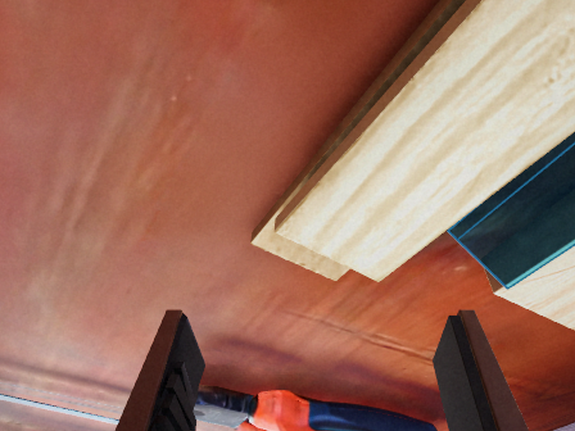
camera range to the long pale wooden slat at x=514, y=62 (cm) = 9.7
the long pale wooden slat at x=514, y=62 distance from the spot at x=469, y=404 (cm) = 8.5
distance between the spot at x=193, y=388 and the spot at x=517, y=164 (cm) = 11.6
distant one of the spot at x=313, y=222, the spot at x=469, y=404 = spot at x=313, y=222
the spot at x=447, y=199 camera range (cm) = 12.7
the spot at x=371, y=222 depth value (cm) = 13.5
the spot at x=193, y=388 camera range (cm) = 12.1
